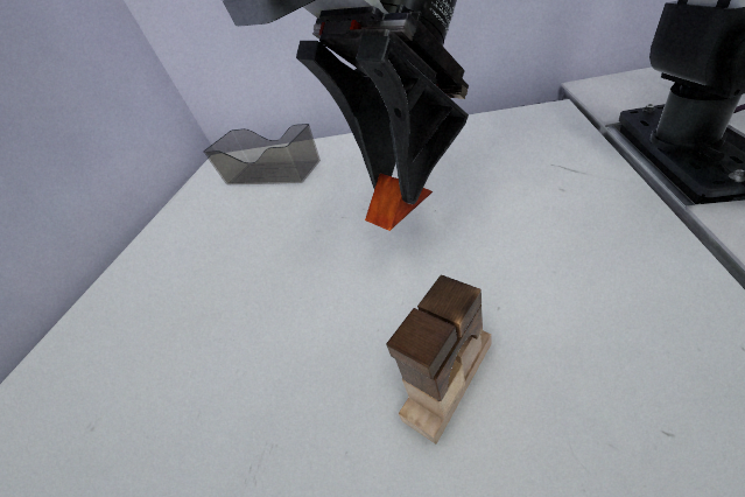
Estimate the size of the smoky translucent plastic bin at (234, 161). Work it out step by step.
True size ~ 17.5 cm
Opposite edges: (209, 160), (318, 151)
Apparent size = sqrt((318 - 209)**2 + (160 - 151)**2) = 109 px
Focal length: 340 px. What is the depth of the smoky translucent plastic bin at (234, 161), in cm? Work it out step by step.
Depth = focal length * true size / apparent size = 340 * 17.5 / 109 = 54.6 cm
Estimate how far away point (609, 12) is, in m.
0.57
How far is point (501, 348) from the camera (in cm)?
28.0
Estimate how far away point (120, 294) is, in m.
0.42
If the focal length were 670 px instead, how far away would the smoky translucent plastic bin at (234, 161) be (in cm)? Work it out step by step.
Depth = focal length * true size / apparent size = 670 * 17.5 / 109 = 107.6 cm
